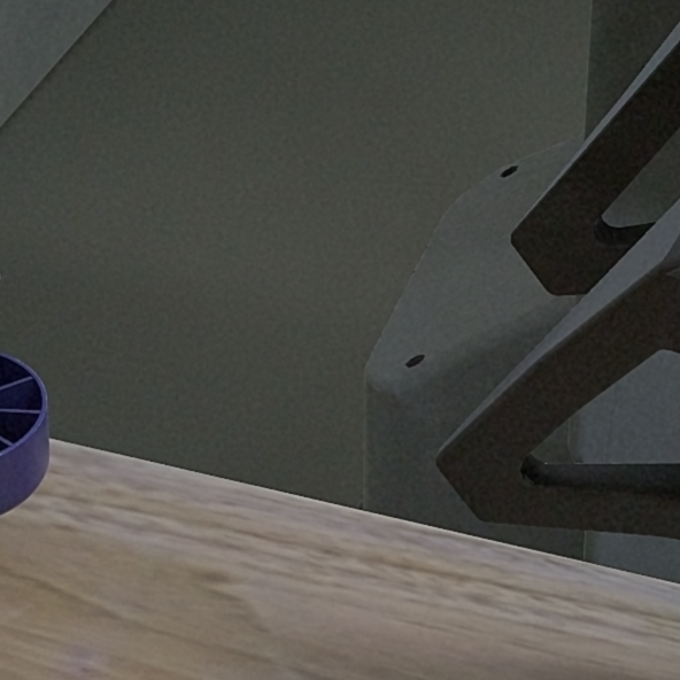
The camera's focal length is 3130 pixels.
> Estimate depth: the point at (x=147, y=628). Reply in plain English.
0.64 m from the camera.
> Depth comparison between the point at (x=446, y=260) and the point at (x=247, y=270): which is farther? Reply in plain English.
The point at (x=247, y=270), I'd say.
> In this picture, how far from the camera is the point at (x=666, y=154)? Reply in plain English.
About 1.23 m.
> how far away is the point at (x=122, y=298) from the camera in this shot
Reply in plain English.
The camera is 2.23 m from the point at (x=122, y=298).
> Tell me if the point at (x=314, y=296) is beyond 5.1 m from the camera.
no
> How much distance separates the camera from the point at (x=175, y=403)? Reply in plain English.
Somewhere near 2.13 m.
